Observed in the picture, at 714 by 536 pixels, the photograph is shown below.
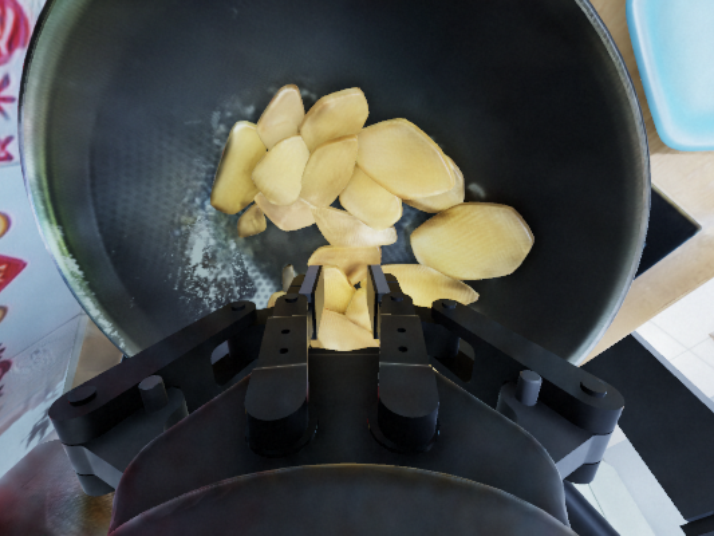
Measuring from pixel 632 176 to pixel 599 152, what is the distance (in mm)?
16

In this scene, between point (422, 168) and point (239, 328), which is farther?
point (422, 168)

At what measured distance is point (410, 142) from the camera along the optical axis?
0.18 m

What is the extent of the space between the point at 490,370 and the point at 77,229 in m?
0.23

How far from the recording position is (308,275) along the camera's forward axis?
14.1cm

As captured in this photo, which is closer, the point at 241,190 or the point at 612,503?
the point at 241,190

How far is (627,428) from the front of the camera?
611mm

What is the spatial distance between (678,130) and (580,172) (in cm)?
15.9

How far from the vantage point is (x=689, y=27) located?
213mm

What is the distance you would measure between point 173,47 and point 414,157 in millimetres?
135

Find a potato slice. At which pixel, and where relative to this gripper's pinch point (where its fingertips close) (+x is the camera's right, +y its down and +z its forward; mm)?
(281, 166), offset (-44, -77, 47)

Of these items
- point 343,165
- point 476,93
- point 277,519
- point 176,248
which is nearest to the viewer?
point 277,519

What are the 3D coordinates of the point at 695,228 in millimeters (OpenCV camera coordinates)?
(301, -35, 273)

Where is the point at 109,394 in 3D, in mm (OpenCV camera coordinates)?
(-57, 29, 70)

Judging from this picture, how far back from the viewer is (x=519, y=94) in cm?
14.0

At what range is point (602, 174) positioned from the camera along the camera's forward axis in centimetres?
13.7

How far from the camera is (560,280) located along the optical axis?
0.18 m

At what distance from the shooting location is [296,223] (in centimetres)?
23.7
